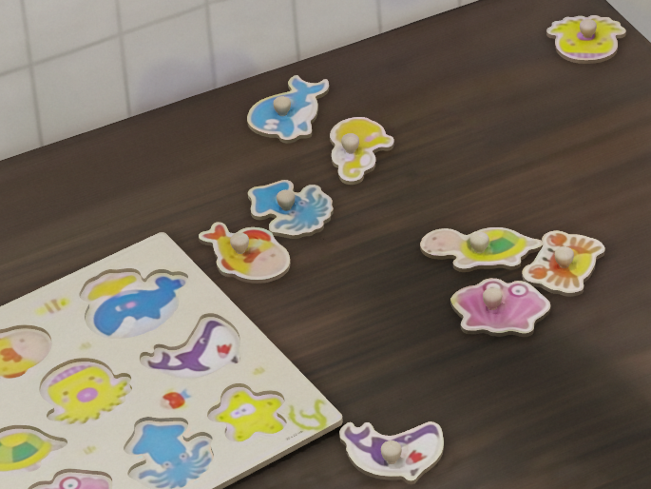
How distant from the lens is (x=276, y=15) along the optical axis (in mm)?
1719

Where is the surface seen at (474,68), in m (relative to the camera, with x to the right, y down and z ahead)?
(0.111, -0.131, 1.727)

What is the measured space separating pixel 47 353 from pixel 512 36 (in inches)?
18.29

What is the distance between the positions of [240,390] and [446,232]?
200mm

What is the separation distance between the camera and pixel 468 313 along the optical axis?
59.85 inches

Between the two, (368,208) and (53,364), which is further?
(368,208)

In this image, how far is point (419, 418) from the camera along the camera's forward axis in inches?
57.28

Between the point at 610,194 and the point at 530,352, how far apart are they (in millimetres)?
169

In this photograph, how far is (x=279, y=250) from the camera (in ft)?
5.166

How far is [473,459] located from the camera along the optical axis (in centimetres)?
142.7

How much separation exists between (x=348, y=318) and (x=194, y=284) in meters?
0.107

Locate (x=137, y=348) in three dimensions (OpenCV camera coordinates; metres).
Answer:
(-0.122, 0.067, 1.504)

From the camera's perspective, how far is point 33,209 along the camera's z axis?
162.3 centimetres

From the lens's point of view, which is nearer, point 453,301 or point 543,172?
point 453,301

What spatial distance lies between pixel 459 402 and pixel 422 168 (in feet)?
0.769

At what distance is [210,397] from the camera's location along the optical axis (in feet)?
4.812

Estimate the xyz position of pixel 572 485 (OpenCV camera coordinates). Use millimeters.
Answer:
(150, 146, 1407)

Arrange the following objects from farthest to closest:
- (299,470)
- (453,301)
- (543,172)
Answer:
(543,172) > (453,301) > (299,470)

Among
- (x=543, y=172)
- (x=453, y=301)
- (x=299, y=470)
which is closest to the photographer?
(x=299, y=470)

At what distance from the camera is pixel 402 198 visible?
5.304ft

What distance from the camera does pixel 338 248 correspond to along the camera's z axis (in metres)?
1.579

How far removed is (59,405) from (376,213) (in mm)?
273

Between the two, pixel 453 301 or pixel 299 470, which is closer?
pixel 299 470
